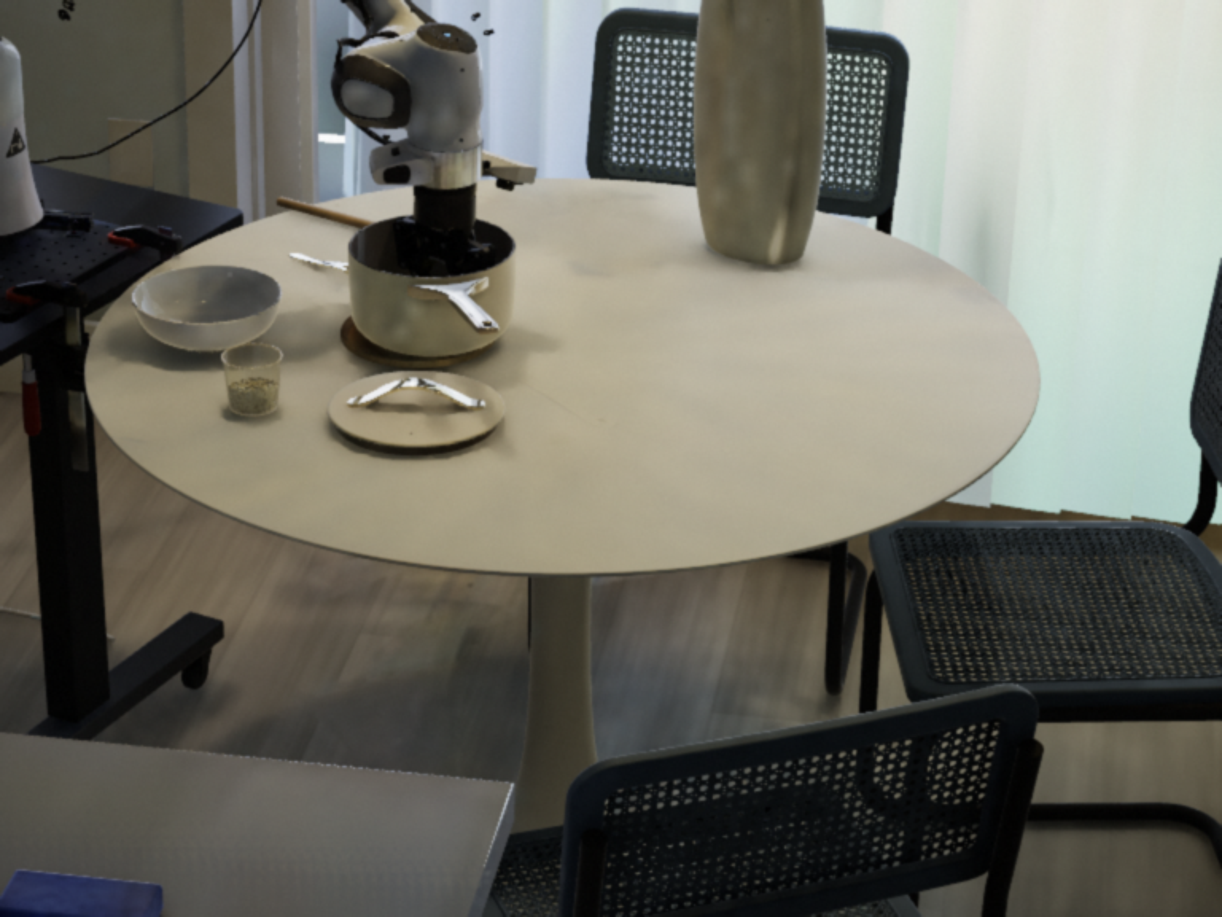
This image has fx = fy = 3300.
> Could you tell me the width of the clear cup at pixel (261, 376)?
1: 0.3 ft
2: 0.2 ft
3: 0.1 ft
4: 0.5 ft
2: 0.2 ft
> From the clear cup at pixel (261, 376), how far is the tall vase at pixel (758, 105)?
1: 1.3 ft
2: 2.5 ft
2: 2.5 ft
